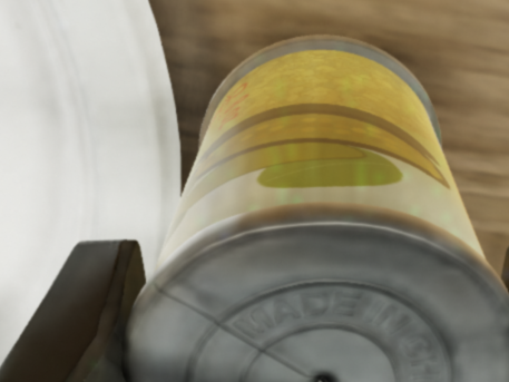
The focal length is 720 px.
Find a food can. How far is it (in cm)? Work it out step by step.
Location: (279, 363)
Edge pixels: (156, 265), (490, 265)
Apparent size = 490 - 156 = 334 px
Physical size: about 3.4 cm
Depth = focal length * physical size / apparent size = 720 * 3.4 / 334 = 7.3 cm
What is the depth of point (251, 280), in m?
0.072
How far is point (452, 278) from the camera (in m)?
0.073
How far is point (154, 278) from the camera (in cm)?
7.2
